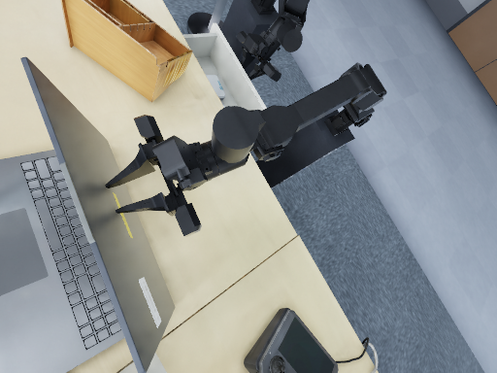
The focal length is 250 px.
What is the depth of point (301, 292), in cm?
60.4
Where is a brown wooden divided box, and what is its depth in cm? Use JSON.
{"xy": [131, 30], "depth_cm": 51.9}
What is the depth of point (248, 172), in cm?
65.0
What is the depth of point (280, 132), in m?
0.391
